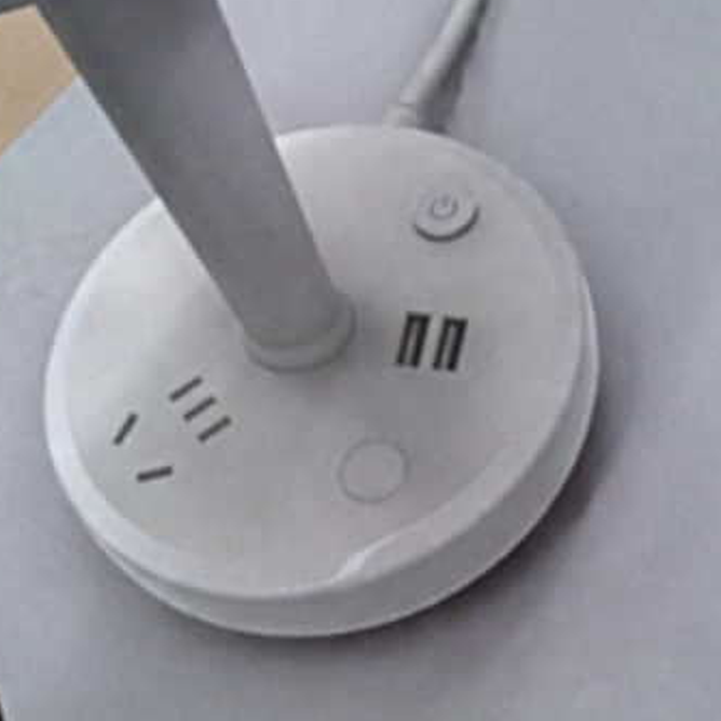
the white lamp power cord at pixel (437,57) depth (from camera) = 29.4 centimetres
the white desk lamp at pixel (229,350) range from camera = 23.6 centimetres
deeper object, point (197,240) vs point (687,329) = point (687,329)
